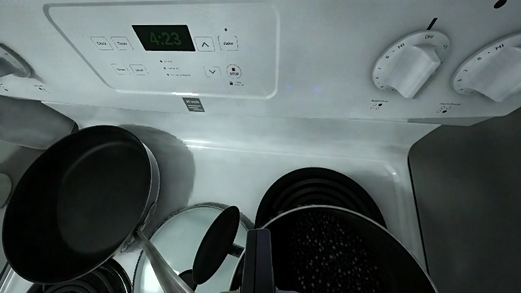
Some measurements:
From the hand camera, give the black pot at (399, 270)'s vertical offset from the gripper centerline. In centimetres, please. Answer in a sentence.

Offset is 14.0 centimetres down.

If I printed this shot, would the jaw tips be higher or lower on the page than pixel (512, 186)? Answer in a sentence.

The jaw tips are lower in the shot.

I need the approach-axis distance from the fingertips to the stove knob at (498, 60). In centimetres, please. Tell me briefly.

8.1 centimetres more.

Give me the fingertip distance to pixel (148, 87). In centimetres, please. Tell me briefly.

Roughly 23.8 centimetres.

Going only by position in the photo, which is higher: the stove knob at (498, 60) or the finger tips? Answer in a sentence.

The stove knob at (498, 60) is higher in the photo.

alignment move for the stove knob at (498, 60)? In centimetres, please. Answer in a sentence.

Jog 20.0 centimetres right and 10.5 centimetres up.

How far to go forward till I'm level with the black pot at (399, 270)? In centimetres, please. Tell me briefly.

9.4 centimetres along the approach axis.

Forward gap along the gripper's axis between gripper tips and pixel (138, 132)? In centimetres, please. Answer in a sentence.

I'd say 31.2 centimetres.

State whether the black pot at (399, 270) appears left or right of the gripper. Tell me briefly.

Should be right.

